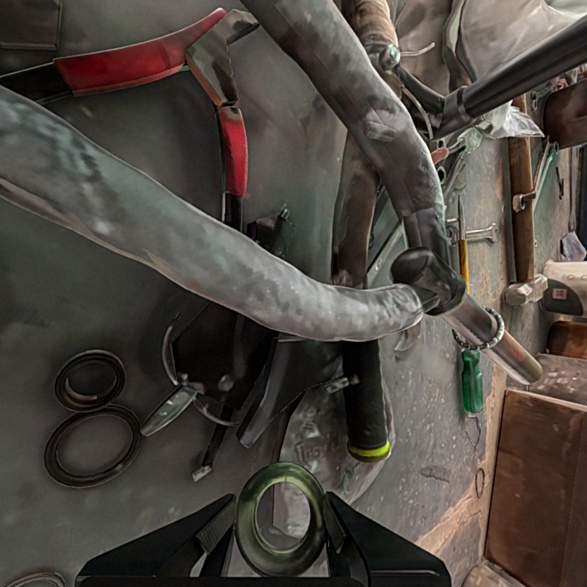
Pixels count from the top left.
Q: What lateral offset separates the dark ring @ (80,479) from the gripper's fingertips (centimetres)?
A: Left 11.1 centimetres
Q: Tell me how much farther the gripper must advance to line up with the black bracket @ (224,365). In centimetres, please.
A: Roughly 3.8 centimetres
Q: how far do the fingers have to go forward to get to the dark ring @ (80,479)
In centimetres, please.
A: Roughly 1.6 centimetres
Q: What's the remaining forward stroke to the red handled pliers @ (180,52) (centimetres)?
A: Roughly 0.8 centimetres
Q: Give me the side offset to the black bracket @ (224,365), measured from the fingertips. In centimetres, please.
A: Left 3.9 centimetres
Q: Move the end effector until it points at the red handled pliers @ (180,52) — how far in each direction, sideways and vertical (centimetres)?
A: Left 5.9 centimetres, up 24.5 centimetres
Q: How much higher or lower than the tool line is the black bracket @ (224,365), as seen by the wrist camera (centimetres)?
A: Up 6.3 centimetres
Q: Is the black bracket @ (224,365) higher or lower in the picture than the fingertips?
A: Higher
